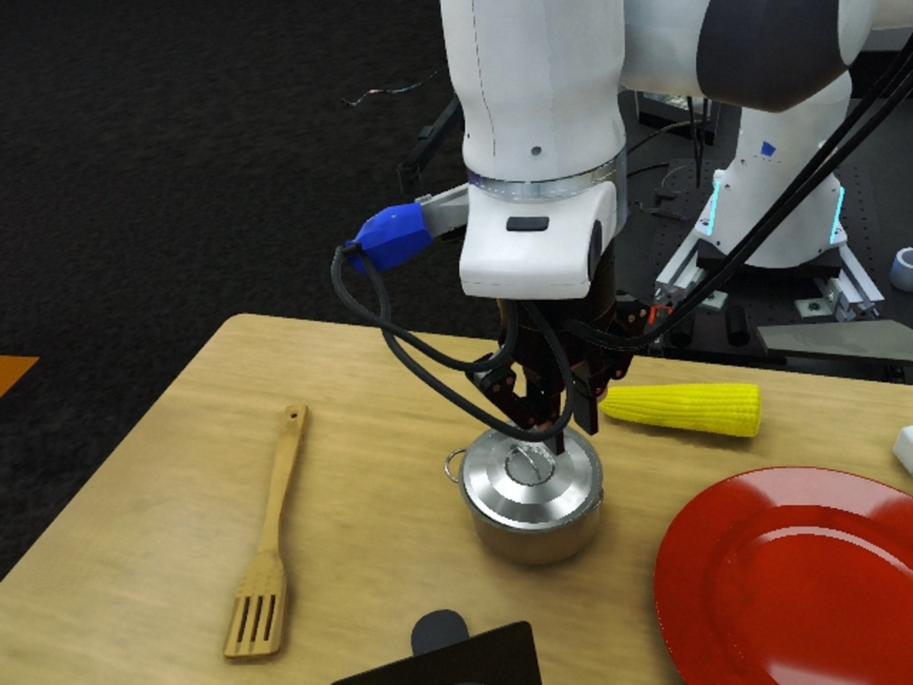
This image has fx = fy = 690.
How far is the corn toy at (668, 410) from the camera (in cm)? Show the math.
True size ≈ 14.4 cm
Edges: (602, 410), (761, 410)
Size in pixels = 761 − 602 = 159 px
Depth = focal length × true size ÷ size in pixels = 690 × 14.4 ÷ 159 = 62.5 cm
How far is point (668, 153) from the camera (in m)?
1.26
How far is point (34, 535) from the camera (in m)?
1.70
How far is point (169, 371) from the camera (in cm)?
211.5
